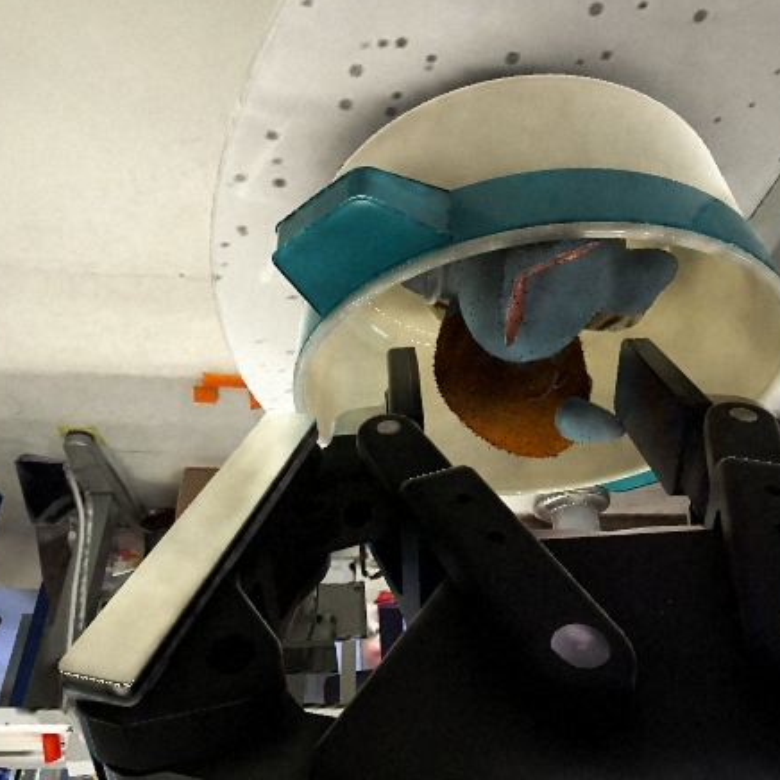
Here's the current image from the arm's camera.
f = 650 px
What lateral offset do the fingertips have to make up to be aligned with the spot at pixel <770, 63>? (in millimeters)
Answer:
right 59
Is the spot at pixel <288, 8> located at the right of the gripper, in this picture?
Answer:
Nope
how far to the spot at pixel <254, 104> from the fingertips
(in millimeters)
Answer:
95
